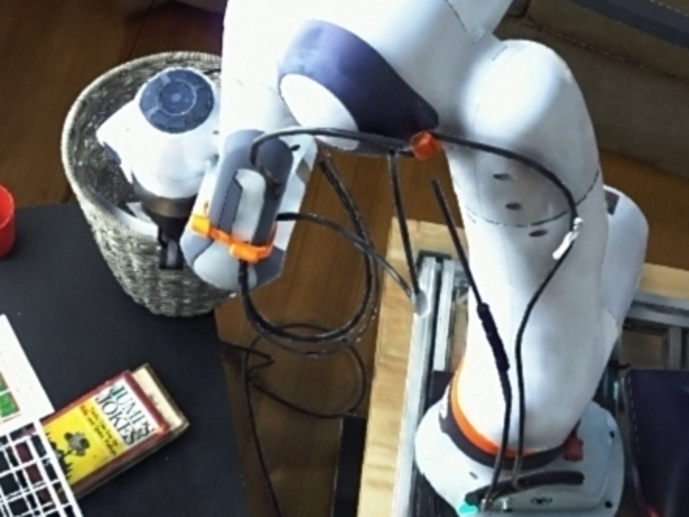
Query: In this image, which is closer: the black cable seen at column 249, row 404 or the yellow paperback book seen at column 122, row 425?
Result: The yellow paperback book
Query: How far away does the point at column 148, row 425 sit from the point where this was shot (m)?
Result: 1.78 m
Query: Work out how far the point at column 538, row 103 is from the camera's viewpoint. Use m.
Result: 0.97 m
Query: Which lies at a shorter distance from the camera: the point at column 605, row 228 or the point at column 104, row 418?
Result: The point at column 605, row 228
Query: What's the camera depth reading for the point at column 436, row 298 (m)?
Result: 1.60 m
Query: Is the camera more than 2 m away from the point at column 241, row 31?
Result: No
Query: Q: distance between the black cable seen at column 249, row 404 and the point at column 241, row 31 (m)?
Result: 1.31 m
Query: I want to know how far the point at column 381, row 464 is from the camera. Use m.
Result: 1.53 m
